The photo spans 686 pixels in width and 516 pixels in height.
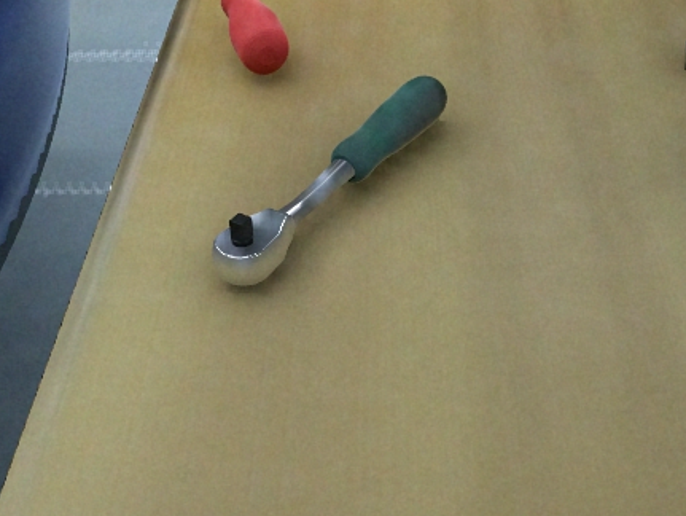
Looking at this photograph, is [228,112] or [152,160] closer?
[152,160]

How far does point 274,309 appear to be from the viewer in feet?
1.459

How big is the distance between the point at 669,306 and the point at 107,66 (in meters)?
1.986

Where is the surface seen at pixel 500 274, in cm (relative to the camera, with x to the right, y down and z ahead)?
(6.1, 0.6, 45.8)

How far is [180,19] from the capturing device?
66.5cm

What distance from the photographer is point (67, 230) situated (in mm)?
1825

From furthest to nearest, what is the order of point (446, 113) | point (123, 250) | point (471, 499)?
point (446, 113), point (123, 250), point (471, 499)

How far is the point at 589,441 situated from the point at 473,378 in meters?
0.047

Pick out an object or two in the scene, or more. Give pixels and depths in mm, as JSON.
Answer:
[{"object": "red handled screwdriver", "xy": [245, 18], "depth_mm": 596}, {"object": "green handled ratchet", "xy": [257, 249], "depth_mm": 447}]

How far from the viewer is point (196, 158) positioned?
1.766 feet

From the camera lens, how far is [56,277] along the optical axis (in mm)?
1723

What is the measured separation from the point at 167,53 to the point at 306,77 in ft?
0.274

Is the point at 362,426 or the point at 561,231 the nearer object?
the point at 362,426

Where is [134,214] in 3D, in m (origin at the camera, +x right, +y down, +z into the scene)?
(-0.090, -0.019, 0.502)

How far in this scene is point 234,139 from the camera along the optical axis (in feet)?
1.808

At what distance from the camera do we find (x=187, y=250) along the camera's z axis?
18.82 inches

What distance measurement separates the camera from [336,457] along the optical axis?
381 millimetres

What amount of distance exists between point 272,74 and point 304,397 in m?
0.247
